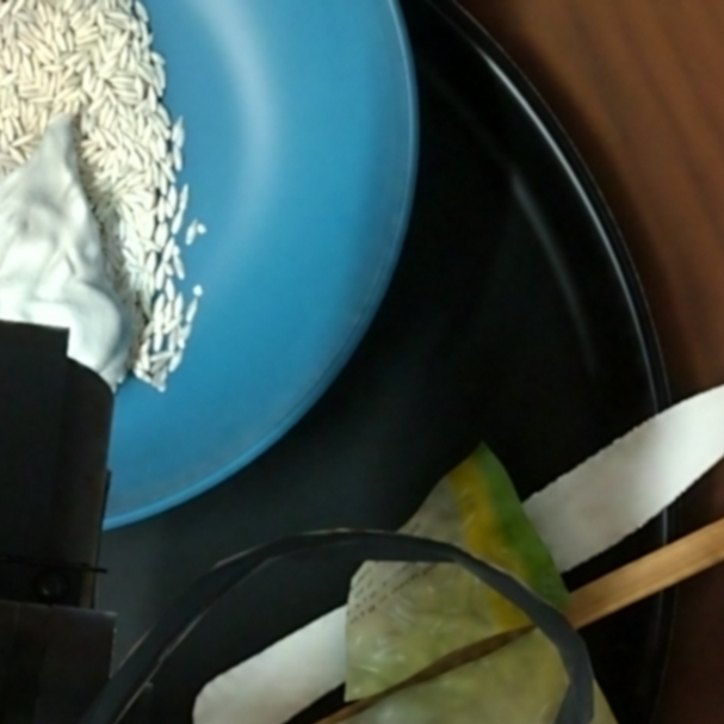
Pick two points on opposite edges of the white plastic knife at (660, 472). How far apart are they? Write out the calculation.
Real size ≈ 2.1 cm
Endpoints: (632, 429), (677, 497)
Apparent size = √((677 − 632)² + (497 − 429)²) = 82 px
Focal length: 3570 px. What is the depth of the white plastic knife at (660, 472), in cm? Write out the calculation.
Depth = focal length × real size / apparent size = 3570 × 2.1 / 82 = 91.4 cm
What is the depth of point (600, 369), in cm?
92.5
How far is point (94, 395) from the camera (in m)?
0.681
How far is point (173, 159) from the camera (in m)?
0.915
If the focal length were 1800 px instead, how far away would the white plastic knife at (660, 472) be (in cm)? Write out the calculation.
Depth = focal length × real size / apparent size = 1800 × 2.1 / 82 = 46.1 cm
